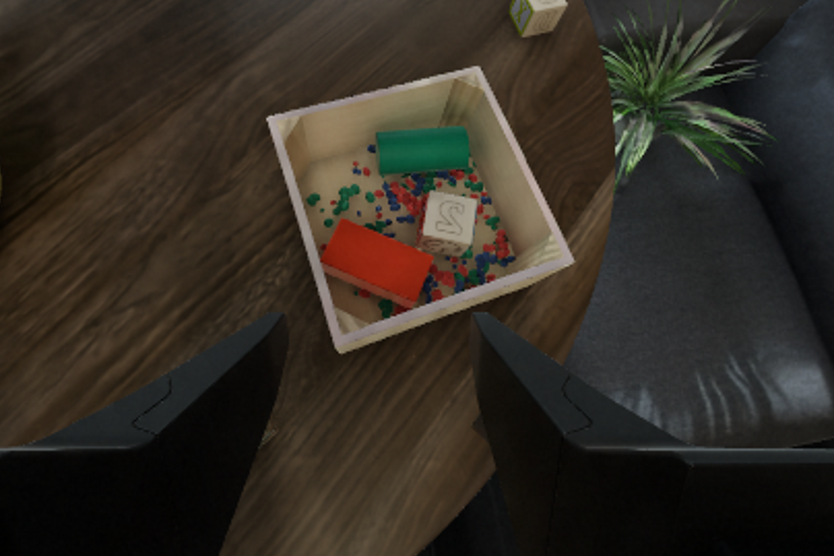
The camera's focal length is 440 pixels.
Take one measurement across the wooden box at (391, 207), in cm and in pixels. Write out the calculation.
Real size: about 13.2 cm
Edges: (301, 235), (530, 167)
Apparent size = sqrt((530 - 301)^2 + (235 - 167)^2) = 239 px
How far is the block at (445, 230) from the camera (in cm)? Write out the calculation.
Real size: about 3.6 cm
Edges: (441, 251), (453, 194)
Apparent size = sqrt((453 - 441)^2 + (251 - 194)^2) = 58 px
Distance = focal length * real size / apparent size = 440 * 3.6 / 58 = 27.3 cm
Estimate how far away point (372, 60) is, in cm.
34.2
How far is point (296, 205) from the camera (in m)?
0.232
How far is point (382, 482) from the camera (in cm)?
24.6
